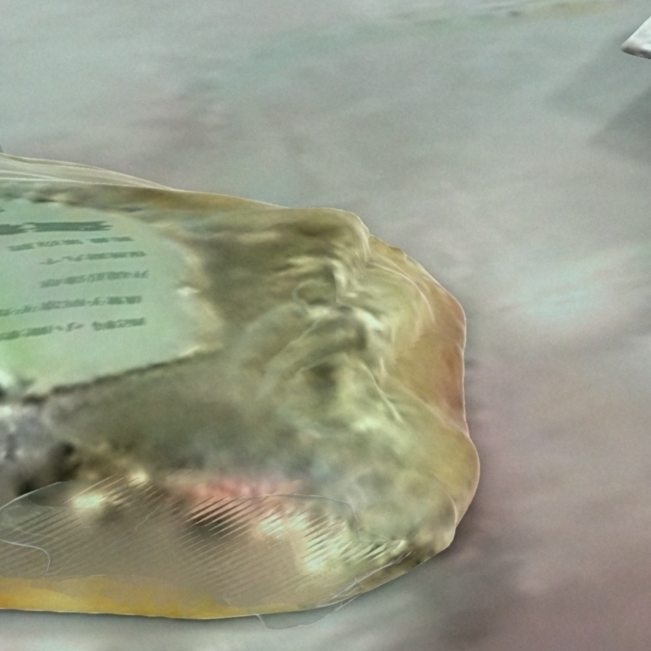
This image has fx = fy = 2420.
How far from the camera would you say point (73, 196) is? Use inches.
about 19.8 inches
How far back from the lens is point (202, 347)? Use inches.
about 18.3 inches
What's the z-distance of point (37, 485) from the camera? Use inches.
about 17.7 inches
